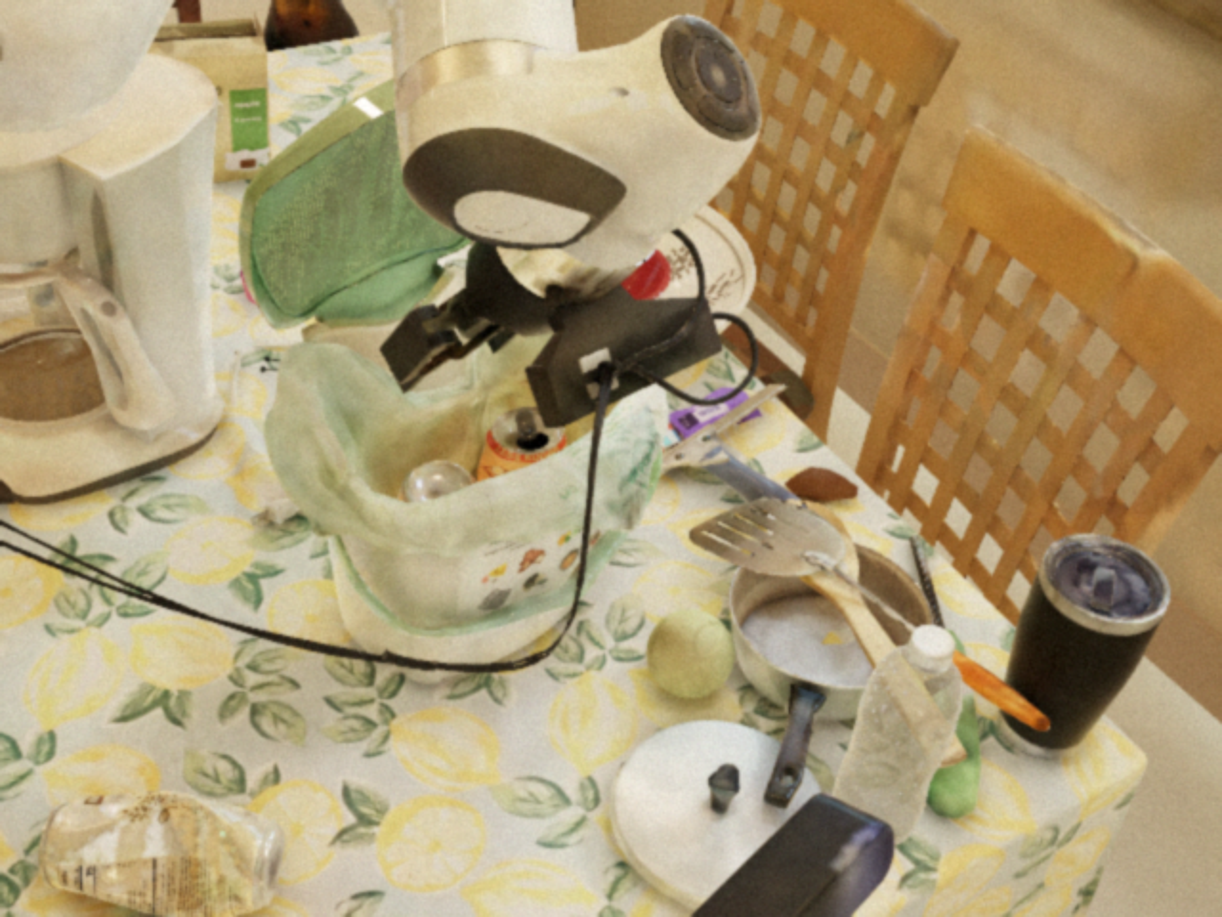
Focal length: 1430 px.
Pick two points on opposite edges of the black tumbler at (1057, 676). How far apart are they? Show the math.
Physical span ≈ 17.9 cm
Edges: (1021, 750), (1125, 542)
Apparent span = √((1125 - 1021)² + (750 - 542)²) = 233 px
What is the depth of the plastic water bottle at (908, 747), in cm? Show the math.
Physical span ≈ 6.3 cm
Edges: (853, 727), (943, 760)
Apparent span = √((943 - 853)² + (760 - 727)²) = 96 px
Distance from the camera = focal length · physical span / apparent span = 1430 · 6.3 / 96 = 93.8 cm
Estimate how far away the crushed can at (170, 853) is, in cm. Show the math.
Physical span ≈ 15.0 cm
Edges: (44, 828), (280, 876)
Apparent span = √((280 - 44)² + (876 - 828)²) = 241 px
Distance from the camera = focal length · physical span / apparent span = 1430 · 15.0 / 241 = 89.0 cm
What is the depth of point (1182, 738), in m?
2.108
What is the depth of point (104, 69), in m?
0.595
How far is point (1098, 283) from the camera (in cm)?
132.8
